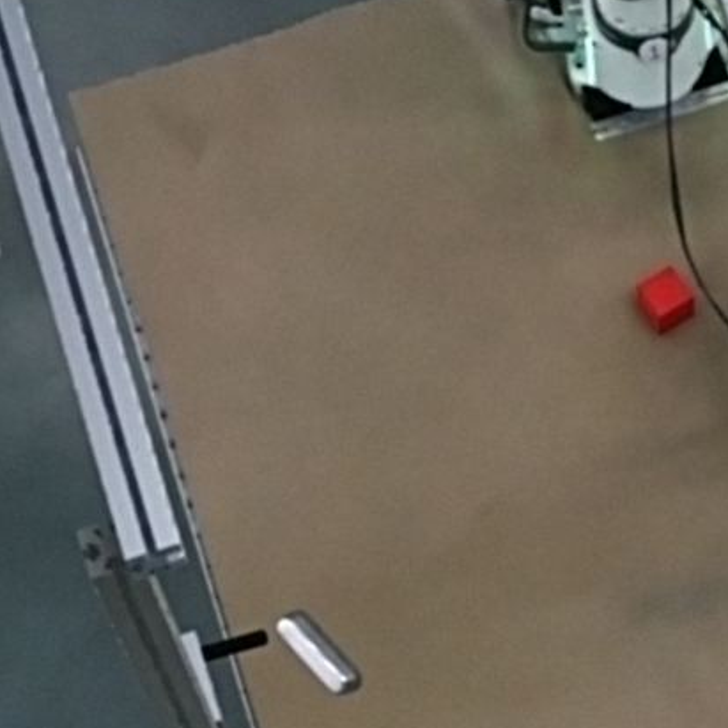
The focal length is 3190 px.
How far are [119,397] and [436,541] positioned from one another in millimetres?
1303

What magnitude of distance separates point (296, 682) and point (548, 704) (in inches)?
11.04

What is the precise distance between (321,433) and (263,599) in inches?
8.40

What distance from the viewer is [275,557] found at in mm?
3595

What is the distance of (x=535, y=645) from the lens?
3.516m

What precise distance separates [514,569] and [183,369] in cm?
46.4

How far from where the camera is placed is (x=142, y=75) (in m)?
3.895

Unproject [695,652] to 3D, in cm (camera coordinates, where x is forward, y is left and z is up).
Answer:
(349.4, -36.5, -31.8)

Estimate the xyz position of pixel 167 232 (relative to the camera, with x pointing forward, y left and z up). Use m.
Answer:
(3.795, 0.232, 0.154)

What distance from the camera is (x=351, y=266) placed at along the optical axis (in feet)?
12.306

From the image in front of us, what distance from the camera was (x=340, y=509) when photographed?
3.614 metres

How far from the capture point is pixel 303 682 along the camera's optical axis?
3.525 metres

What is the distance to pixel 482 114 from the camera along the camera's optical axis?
12.548 ft

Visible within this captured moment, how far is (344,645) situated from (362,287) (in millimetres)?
448

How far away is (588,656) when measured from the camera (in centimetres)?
350.4

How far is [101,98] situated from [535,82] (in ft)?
1.720

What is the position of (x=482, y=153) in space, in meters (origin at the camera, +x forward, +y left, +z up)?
(3.801, -0.141, 0.250)

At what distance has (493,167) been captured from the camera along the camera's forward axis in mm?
3791
